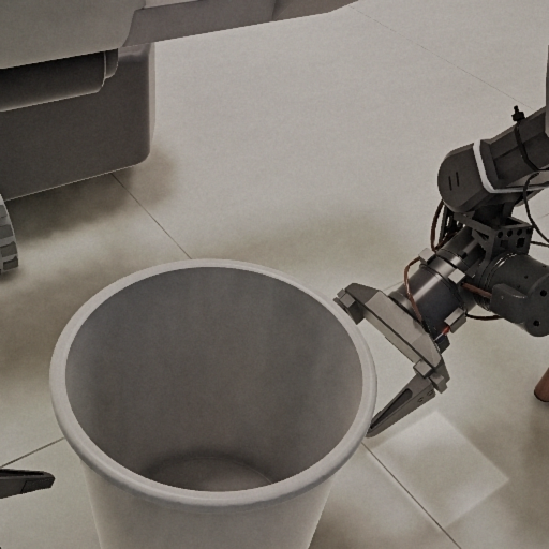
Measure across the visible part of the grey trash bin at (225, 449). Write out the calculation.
True span: about 21.9 cm
Opposite edges: (51, 404), (376, 404)
Apparent span = 376 - 51 = 325 px
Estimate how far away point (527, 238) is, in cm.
63.4
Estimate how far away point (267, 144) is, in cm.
121.9
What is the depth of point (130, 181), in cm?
109.9
